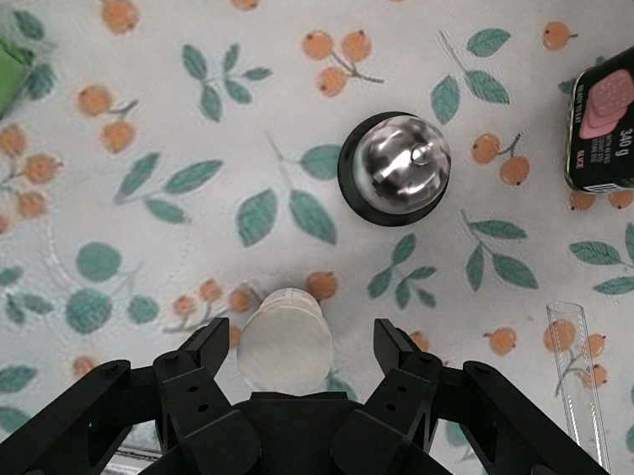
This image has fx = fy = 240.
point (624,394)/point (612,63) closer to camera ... Point (612,63)
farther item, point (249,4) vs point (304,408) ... Point (249,4)
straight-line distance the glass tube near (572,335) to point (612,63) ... 0.191 meters
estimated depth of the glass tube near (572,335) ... 0.181 meters
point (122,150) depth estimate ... 0.172 meters
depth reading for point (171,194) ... 0.176 meters
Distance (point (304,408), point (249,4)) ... 0.242 meters
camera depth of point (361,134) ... 0.173 meters
